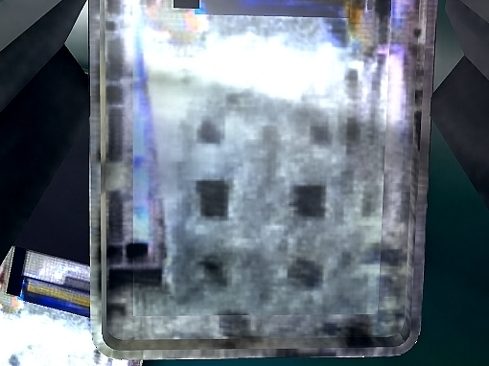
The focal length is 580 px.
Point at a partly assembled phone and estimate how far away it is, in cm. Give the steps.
Pixel: (274, 109)
Edges: (89, 92), (433, 92)
Apparent size = 433 - 89 = 344 px
Real size ≈ 5.7 cm
Distance from the camera = focal length · real size / apparent size = 580 · 5.7 / 344 = 9.6 cm
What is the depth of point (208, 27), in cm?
9.8
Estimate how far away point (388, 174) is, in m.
0.10
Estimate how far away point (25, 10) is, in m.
0.07
